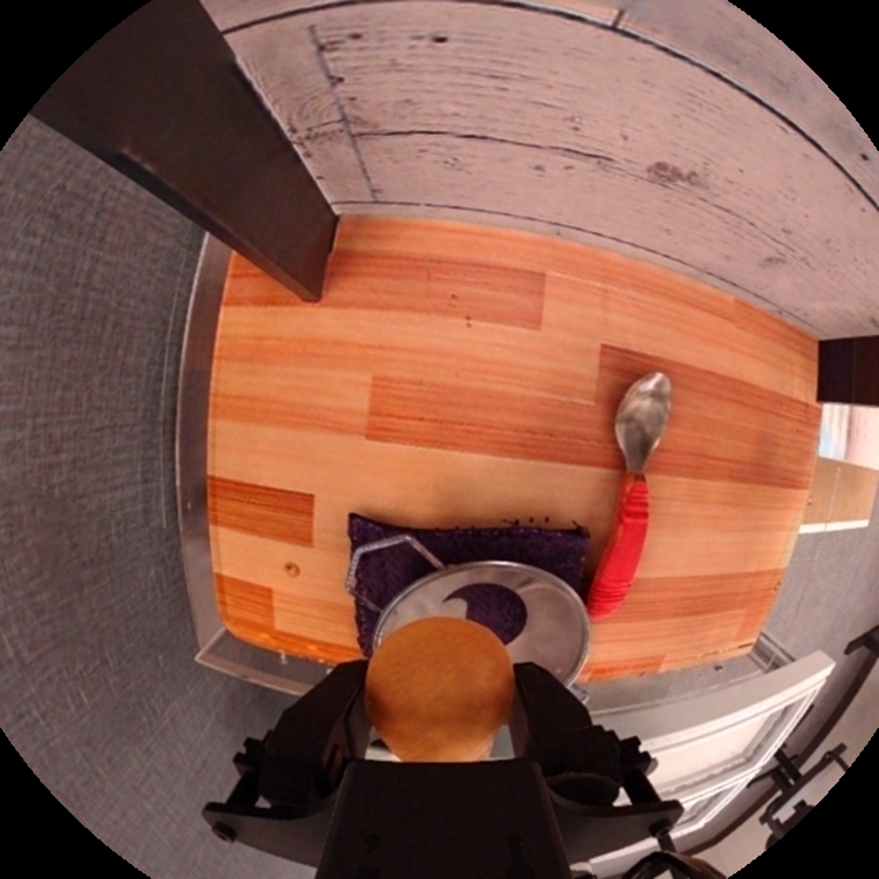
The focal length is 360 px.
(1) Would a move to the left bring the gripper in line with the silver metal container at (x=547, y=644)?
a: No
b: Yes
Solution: a
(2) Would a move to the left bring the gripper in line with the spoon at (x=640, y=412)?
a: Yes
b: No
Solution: b
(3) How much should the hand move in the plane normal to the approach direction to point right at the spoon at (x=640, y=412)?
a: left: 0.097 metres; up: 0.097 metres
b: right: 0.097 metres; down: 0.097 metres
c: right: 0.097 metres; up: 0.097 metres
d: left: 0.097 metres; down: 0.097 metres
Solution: c
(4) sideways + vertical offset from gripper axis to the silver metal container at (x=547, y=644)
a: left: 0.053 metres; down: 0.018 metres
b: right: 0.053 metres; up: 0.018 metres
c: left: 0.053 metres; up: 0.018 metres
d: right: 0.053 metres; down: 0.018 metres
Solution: d
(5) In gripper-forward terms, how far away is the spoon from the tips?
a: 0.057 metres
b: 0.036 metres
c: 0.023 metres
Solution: a
